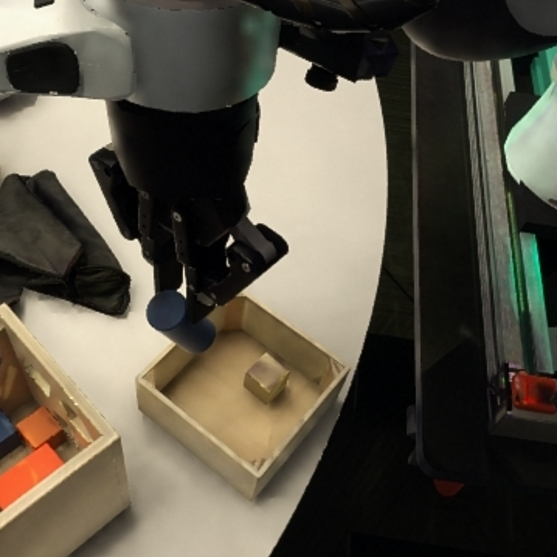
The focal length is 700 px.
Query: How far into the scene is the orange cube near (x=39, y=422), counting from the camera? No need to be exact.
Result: 22in
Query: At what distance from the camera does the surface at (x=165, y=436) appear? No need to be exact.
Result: 24in
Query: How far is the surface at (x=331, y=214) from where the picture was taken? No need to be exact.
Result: 31in
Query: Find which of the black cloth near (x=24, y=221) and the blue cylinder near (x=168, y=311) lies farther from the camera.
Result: the black cloth
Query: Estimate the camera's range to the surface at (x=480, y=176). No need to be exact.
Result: 27in
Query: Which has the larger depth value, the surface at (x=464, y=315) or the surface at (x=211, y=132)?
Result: the surface at (x=464, y=315)
